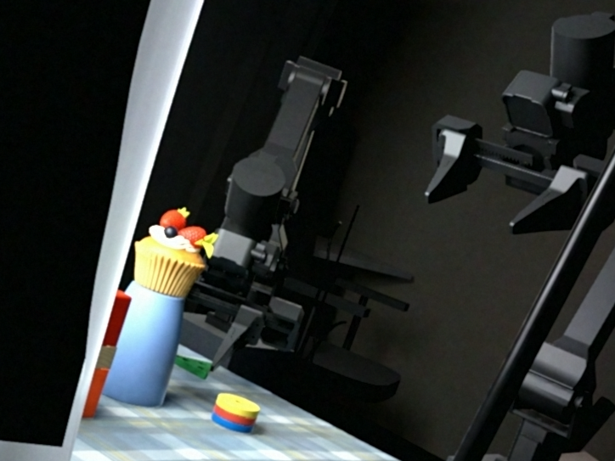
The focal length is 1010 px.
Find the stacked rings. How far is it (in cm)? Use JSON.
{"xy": [235, 403], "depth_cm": 98.3}
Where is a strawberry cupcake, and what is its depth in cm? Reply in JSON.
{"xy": [160, 265], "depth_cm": 92.6}
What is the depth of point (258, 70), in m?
2.053
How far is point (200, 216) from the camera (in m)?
2.130
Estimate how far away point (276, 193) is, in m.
1.069
